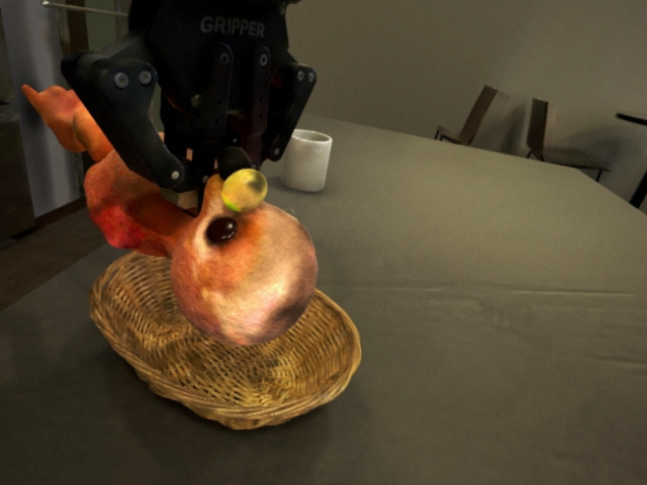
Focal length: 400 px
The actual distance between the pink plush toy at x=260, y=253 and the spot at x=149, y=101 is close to 7.8 cm.
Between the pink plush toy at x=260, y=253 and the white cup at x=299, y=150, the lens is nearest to the pink plush toy.
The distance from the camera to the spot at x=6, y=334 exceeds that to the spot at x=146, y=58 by 16.6 cm.
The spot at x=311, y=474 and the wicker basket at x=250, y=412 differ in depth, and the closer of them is the wicker basket at x=250, y=412.
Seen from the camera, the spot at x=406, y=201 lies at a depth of 78.2 cm.
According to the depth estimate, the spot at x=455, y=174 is 103.7 cm from the camera.
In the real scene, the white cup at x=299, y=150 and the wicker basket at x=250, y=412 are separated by 53.5 cm, point to point.
